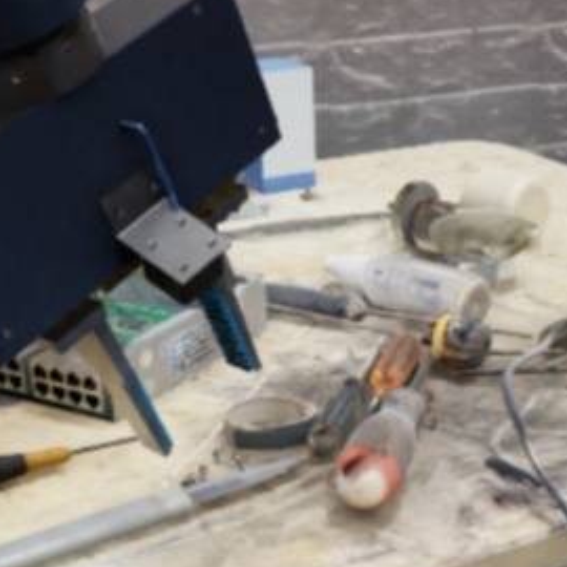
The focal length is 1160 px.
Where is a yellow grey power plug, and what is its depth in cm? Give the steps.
Position in the image: (465, 339)
Opposite edges: (422, 338), (490, 346)
Size in pixels = √((490 − 422)² + (346 − 338)²) = 68 px
Physical size ≈ 4.8 cm
Depth = focal length × physical size / size in pixels = 1160 × 4.8 / 68 = 81.9 cm
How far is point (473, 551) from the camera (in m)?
0.58
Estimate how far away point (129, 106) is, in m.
0.43
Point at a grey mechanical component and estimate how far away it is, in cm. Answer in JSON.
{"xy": [507, 196], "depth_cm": 99.9}
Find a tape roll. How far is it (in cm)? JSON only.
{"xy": [301, 423], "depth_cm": 69.1}
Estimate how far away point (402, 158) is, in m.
1.35
